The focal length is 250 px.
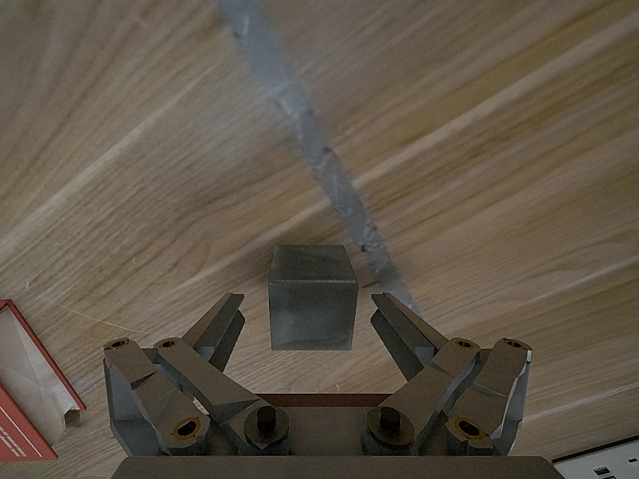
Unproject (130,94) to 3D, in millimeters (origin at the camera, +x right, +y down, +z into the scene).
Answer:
(-119, -90, 147)

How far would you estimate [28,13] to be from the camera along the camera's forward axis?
0.127m

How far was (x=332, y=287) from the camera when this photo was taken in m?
0.153

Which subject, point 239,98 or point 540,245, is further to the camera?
point 540,245

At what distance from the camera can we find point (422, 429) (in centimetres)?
6.1

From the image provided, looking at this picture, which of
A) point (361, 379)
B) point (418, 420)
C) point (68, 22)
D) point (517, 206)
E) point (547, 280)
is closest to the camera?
point (418, 420)

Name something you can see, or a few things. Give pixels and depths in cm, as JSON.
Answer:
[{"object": "small grey block", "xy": [304, 311], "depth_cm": 15.8}]

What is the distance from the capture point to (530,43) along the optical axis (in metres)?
0.161

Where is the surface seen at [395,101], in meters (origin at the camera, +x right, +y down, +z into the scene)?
(0.046, -0.087, 0.166)

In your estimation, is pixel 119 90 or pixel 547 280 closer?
pixel 119 90

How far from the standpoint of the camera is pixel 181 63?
144mm

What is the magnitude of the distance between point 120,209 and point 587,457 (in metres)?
0.573

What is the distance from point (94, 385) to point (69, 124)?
255 mm

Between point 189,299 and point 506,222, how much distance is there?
0.860ft

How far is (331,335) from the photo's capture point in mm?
168

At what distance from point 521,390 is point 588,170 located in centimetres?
18.3

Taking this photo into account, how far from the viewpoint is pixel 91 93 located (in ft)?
0.474

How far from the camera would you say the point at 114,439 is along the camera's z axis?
27.9 cm
